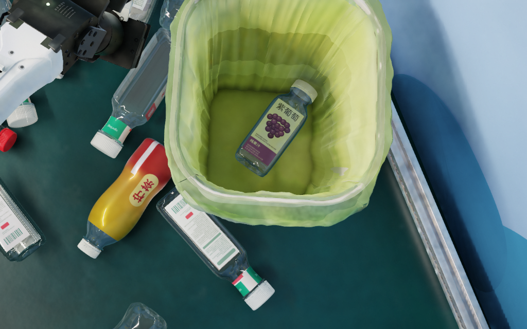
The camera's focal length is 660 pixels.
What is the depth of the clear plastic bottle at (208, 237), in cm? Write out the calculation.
Physical size: about 18.3 cm
Edge pixels: (168, 192), (255, 290)
Apparent size = sqrt((255 - 168)^2 + (290 - 192)^2) = 131 px
Distance from the camera = focal length * physical size / apparent size = 660 * 18.3 / 131 = 92.2 cm
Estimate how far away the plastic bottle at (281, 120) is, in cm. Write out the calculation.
Physical size: about 14.0 cm
Edge pixels: (247, 168), (303, 91)
Apparent size = sqrt((303 - 247)^2 + (168 - 91)^2) = 95 px
Distance from the camera = focal length * physical size / apparent size = 660 * 14.0 / 95 = 97.3 cm
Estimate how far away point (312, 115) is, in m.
1.004
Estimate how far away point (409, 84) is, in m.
0.946
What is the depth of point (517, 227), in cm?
79.4
